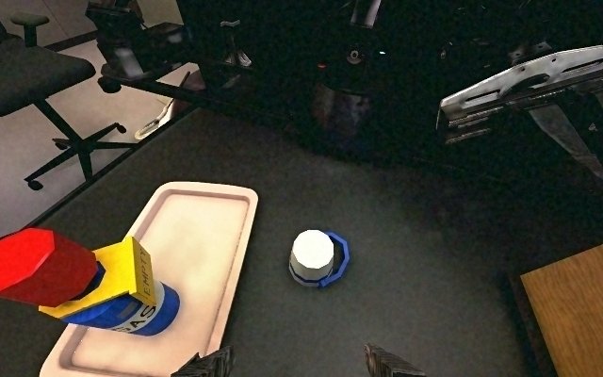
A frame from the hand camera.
Question: Find how much the spot at (x=505, y=108) is above or below the end effector axis, per the wrist camera. Measure in inches. Positive means down.
Answer: -5.8

Question: how far are the fingertips from the tag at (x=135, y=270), in inches?
Answer: 4.8

Question: If I want the jaws centered on the pail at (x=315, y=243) vertically in the wrist view, how far up or down do I go, in inches? Count down as positive.
Answer: -0.6

